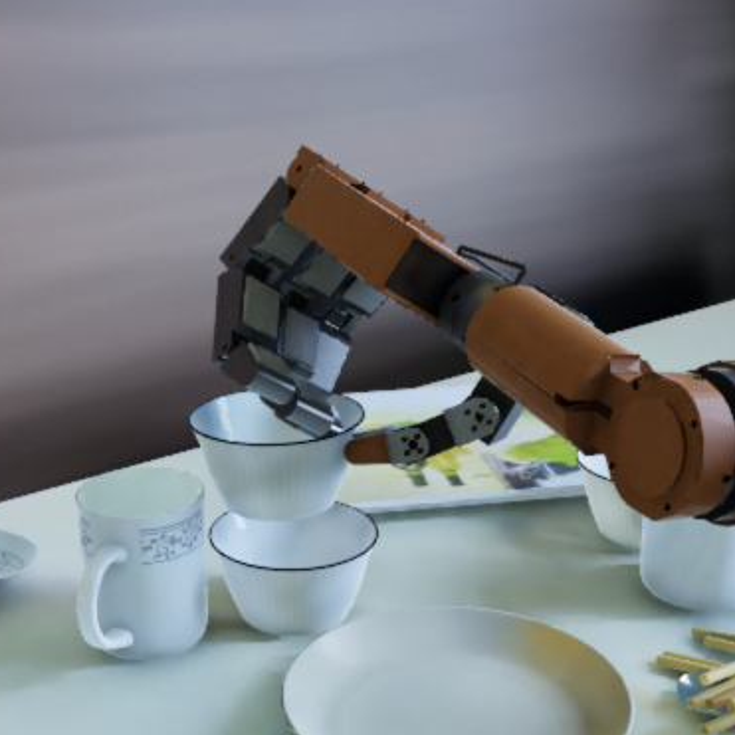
Question: How much more remote from the camera is point x=458, y=460 than the white mug at x=135, y=541, in inches? Return JSON.
Answer: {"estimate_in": 13.3}

Question: How much more remote from the camera is point x=199, y=533 than point x=728, y=524, in inches? Return JSON.
Answer: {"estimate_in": 9.5}

Question: How much more remote from the camera is point x=502, y=464 than point x=359, y=621, in inches? Return JSON.
Answer: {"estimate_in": 12.0}

Question: How far would I have to move to get from point x=199, y=533 to the white mug at x=135, y=541 in a straight line, in inches? Return JSON.
Answer: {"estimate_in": 1.8}

Question: Tell me the distance from the camera to point x=662, y=547. Use inches. Return JSON.
Answer: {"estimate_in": 35.3}

Question: Does point x=476, y=676 fall at a range of less than 60 inches from the camera? Return JSON.
Answer: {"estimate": true}

